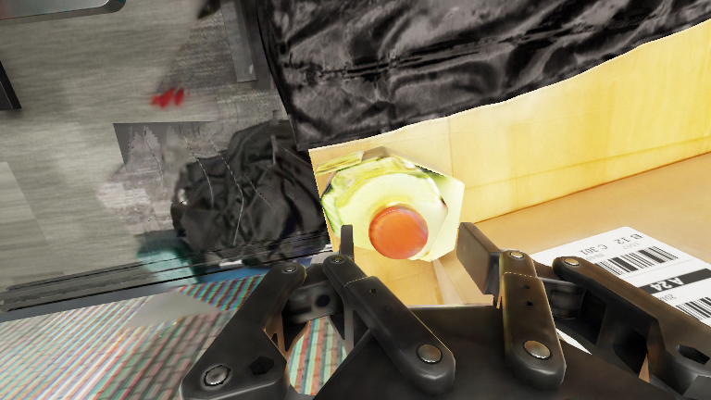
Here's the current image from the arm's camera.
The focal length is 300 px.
Operator: Are my fingertips within 6.5 cm of the emergency stop button seen at <388, 208>?
Robot: Yes.
Operator: Robot, is point <358, 224> under 9.3 cm from your finger tips?
Robot: Yes.
Operator: Depth reading at point <657, 253>?
Robot: About 19.9 cm.
